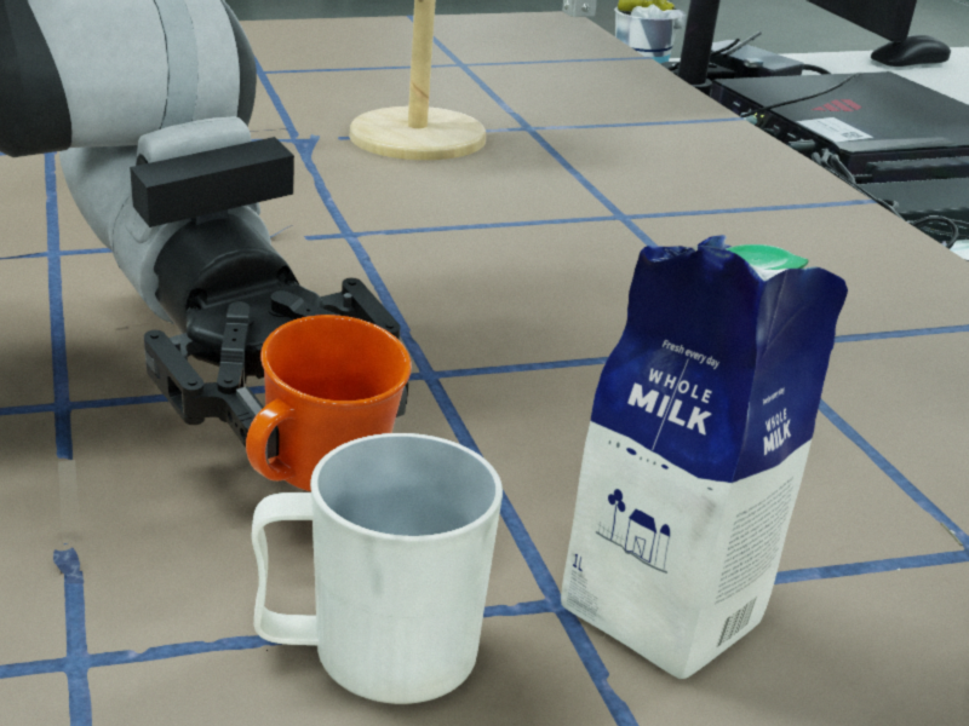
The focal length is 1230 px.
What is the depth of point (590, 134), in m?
1.246
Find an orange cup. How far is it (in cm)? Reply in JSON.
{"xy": [305, 364], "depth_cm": 66.7}
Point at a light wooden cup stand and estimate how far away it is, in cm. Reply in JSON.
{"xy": [413, 122], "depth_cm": 121.0}
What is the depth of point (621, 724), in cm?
55.1
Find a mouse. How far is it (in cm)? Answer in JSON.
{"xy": [927, 47], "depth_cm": 178.7}
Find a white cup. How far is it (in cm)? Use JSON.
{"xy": [391, 529], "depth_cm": 59.2}
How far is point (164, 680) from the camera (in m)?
0.567
